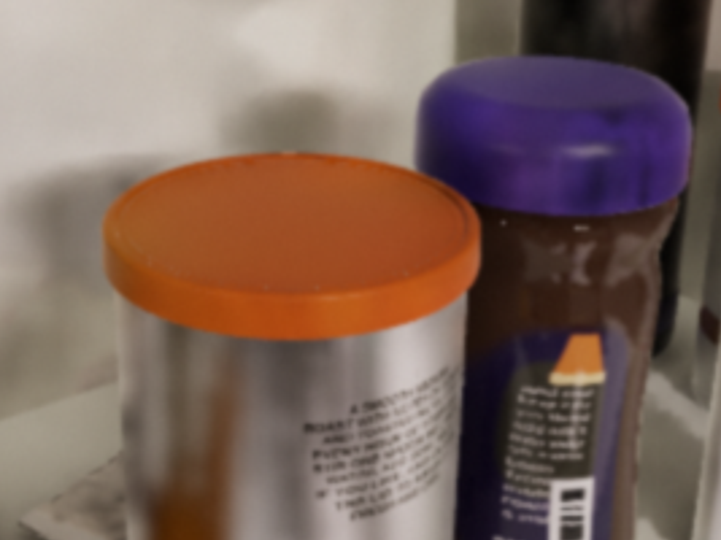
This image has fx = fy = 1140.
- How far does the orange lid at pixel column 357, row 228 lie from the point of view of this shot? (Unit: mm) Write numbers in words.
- two hundred twenty-eight millimetres
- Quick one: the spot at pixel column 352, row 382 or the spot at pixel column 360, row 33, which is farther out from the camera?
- the spot at pixel column 360, row 33
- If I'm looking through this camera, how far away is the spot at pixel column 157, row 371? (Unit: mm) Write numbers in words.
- two hundred sixteen millimetres
